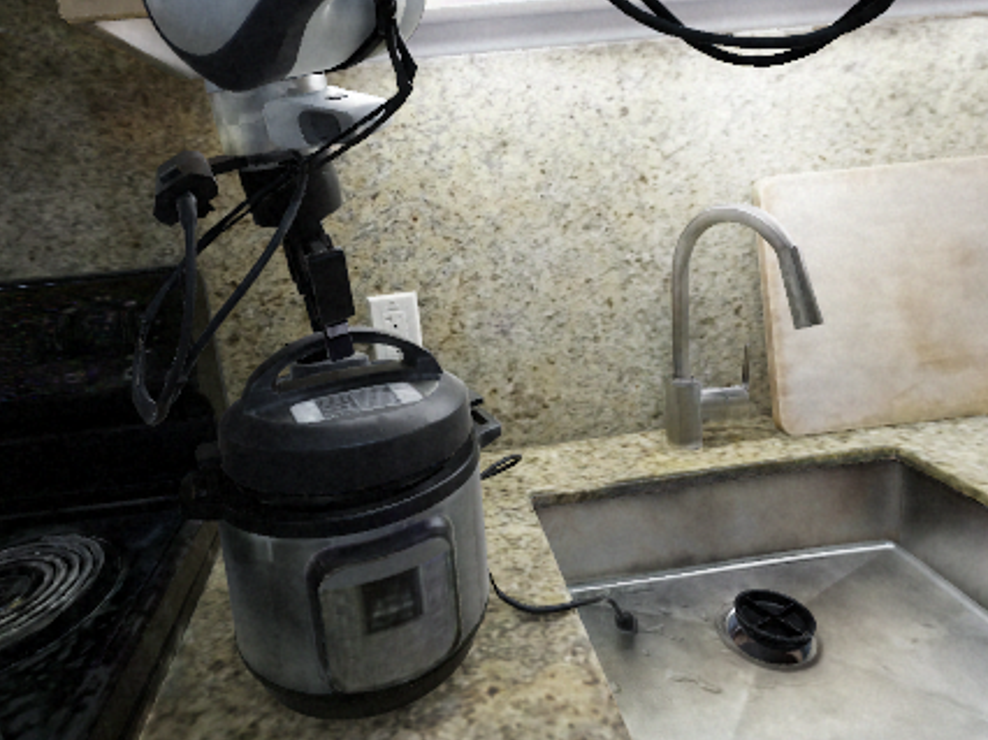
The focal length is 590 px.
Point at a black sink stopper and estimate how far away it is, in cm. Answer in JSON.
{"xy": [775, 615], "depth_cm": 71.0}
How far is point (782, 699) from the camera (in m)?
0.63
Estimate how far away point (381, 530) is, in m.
0.44
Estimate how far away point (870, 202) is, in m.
0.85
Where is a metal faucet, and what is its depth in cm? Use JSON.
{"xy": [701, 400], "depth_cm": 84.5}
